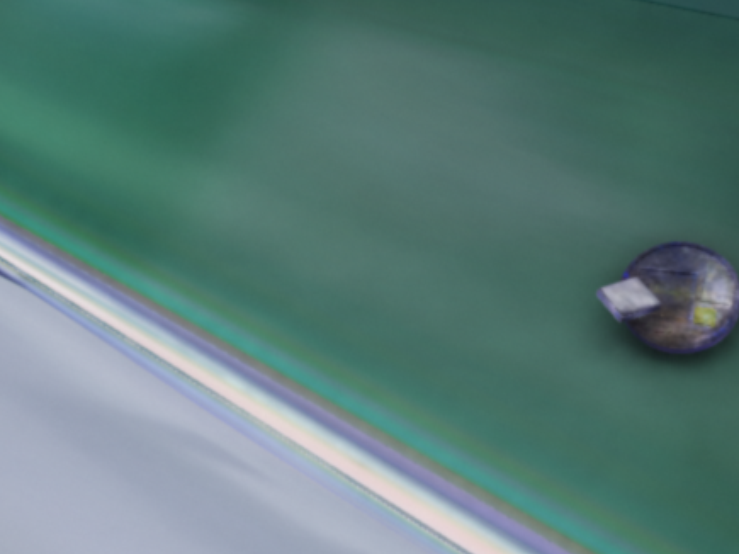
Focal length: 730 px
pixel 704,252 z distance from camera	26.3 cm.
pixel 721,259 distance from viewpoint	25.9 cm.
pixel 656,260 camera range	26.9 cm.
pixel 687,322 to pixel 656,260 straight line	2.6 cm.
